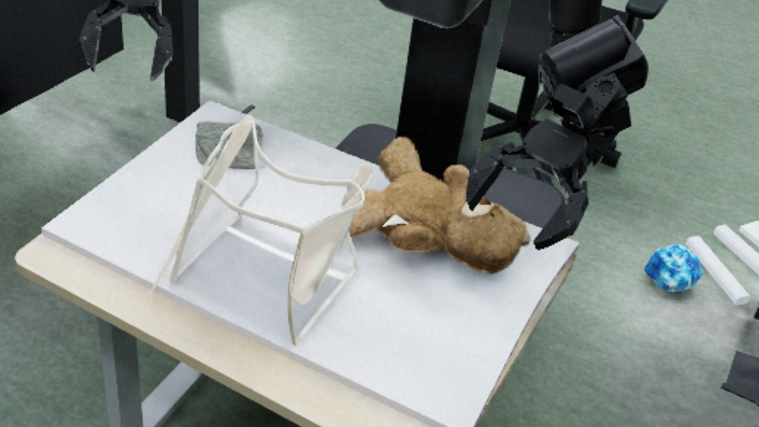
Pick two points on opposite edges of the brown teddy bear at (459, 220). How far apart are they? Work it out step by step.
Real span ≈ 25.1 cm
Edges: (384, 189), (522, 247)
Span in pixels = √((522 - 384)² + (247 - 189)²) = 150 px
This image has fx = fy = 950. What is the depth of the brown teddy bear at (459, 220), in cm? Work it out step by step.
Depth = focal length × real span / span in pixels = 950 × 25.1 / 150 = 159.0 cm
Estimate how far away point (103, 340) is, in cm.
182.0
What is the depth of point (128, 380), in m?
1.921
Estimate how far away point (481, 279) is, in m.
1.606
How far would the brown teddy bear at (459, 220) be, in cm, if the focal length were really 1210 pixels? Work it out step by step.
Depth = focal length × real span / span in pixels = 1210 × 25.1 / 150 = 202.5 cm
